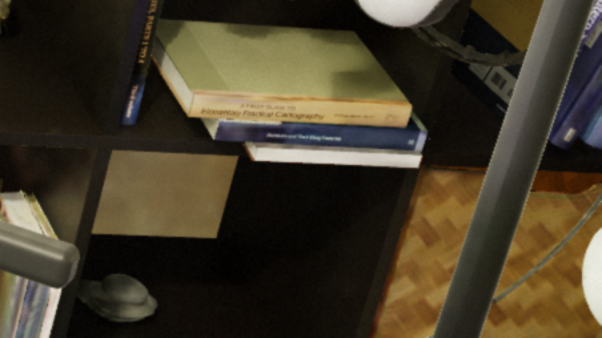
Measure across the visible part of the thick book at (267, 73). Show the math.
Real size ≈ 25.3 cm
Edge pixels: (157, 66), (394, 81)
Size in the image = √((394 - 157)² + (81 - 66)²) = 237 px
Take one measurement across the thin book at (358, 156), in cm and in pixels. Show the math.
Real size ≈ 19.1 cm
Edge pixels: (246, 151), (421, 160)
Size in the image = √((421 - 246)² + (160 - 151)²) = 175 px
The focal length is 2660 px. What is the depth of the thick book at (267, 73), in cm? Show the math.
Depth = focal length · real size / size in the image = 2660 · 25.3 / 237 = 284.0 cm
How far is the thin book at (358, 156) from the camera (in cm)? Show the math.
Depth = focal length · real size / size in the image = 2660 · 19.1 / 175 = 290.3 cm
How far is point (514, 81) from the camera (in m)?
2.899
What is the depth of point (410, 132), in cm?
275.7
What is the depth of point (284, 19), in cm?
303.8
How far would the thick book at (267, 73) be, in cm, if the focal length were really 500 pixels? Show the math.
Depth = focal length · real size / size in the image = 500 · 25.3 / 237 = 53.4 cm
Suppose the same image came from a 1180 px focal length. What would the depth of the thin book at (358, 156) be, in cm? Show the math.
Depth = focal length · real size / size in the image = 1180 · 19.1 / 175 = 128.8 cm
